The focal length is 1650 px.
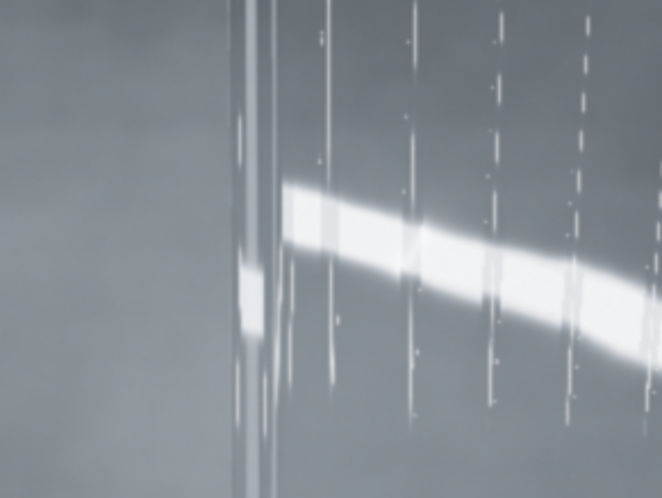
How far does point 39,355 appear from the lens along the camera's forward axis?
7.78 inches

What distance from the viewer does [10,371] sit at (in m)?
0.198

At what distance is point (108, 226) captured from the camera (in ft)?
0.629

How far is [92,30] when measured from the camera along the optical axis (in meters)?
0.183

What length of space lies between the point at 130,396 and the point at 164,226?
0.075 ft

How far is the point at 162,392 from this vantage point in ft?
0.657

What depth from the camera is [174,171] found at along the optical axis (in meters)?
0.189

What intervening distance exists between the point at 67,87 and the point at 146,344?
0.033 meters

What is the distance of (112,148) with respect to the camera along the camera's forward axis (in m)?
0.188

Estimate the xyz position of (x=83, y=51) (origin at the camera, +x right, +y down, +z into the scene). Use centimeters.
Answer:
(-2.8, -2.2, 18.4)

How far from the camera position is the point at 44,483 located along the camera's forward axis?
0.670 ft

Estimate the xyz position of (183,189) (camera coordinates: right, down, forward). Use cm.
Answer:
(-1.7, -0.7, 19.0)

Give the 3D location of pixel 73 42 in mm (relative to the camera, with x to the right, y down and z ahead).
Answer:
(-29, -23, 183)

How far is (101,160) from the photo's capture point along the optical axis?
0.619 feet
